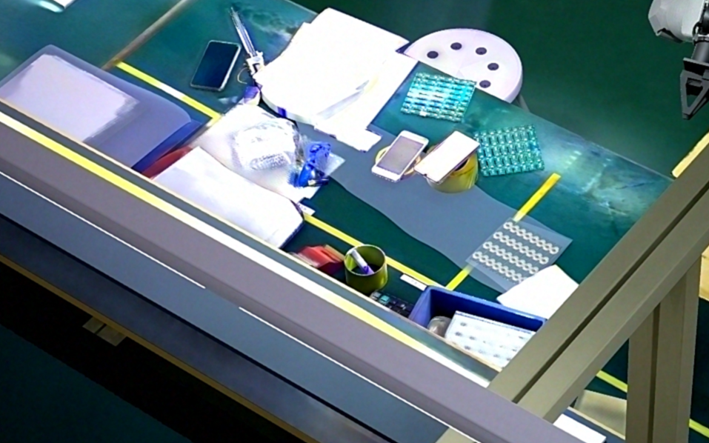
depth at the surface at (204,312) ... 403 cm
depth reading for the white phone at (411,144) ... 448 cm
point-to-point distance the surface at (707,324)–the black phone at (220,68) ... 128 cm
